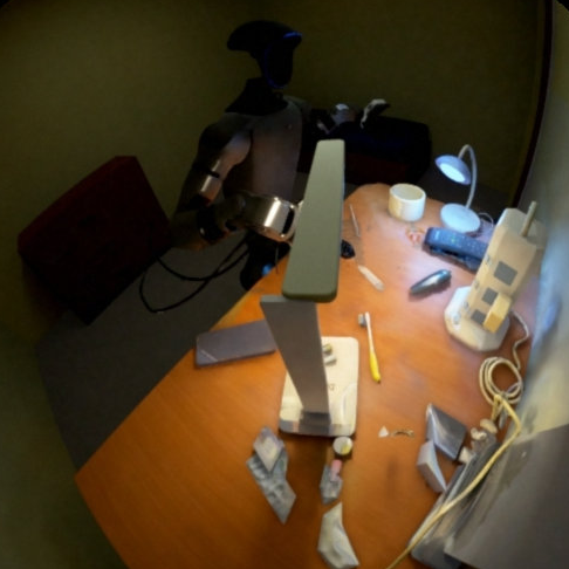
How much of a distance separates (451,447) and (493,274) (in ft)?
0.918

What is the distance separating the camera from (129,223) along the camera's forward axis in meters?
1.739

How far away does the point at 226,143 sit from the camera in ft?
1.449

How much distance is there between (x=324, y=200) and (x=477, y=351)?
1.406 ft

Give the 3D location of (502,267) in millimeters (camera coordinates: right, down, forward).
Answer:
(329, -31, 335)

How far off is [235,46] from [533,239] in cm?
59.1

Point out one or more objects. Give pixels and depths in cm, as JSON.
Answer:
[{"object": "folding desk lamp", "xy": [314, 399], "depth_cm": 35.2}, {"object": "white power strip tower", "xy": [495, 295], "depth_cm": 37.1}, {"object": "cream cylinder", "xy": [411, 206], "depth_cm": 67.8}, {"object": "gooseneck lamp", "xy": [459, 213], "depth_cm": 66.6}]

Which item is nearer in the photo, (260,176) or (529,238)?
(529,238)

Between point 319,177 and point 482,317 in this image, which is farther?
point 482,317

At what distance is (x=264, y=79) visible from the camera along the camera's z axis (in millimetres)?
440

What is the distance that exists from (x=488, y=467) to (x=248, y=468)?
36.5cm

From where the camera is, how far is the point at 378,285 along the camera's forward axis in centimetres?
59.2

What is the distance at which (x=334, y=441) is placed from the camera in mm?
383

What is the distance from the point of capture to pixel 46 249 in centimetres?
130.7

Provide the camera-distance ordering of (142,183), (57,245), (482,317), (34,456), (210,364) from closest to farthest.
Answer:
(482,317)
(210,364)
(34,456)
(57,245)
(142,183)

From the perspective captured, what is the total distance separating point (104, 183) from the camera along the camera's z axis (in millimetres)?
1478

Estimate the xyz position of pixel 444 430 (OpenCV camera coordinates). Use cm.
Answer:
(25.6, 22.8, 35.4)

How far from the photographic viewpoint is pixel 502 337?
434mm
